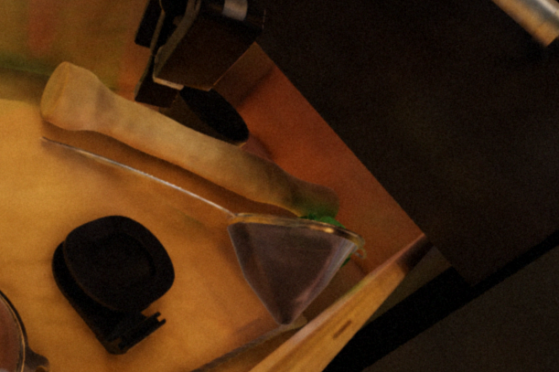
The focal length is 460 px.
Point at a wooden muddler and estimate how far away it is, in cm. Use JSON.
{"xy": [210, 159], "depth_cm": 34.8}
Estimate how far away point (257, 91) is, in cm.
53.4
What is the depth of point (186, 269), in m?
0.285
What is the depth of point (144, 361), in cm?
21.7
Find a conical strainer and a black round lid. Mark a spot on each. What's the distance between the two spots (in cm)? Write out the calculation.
Conical strainer: at (287, 279), depth ≈ 30.2 cm
Black round lid: at (119, 290), depth ≈ 21.6 cm
Offset in the image plane ≈ 8.8 cm
Depth offset = 30.2 - 21.6 = 8.6 cm
Total distance = √(offset in the image plane² + depth offset²) = √(8.8² + 8.6²) = 12.3 cm
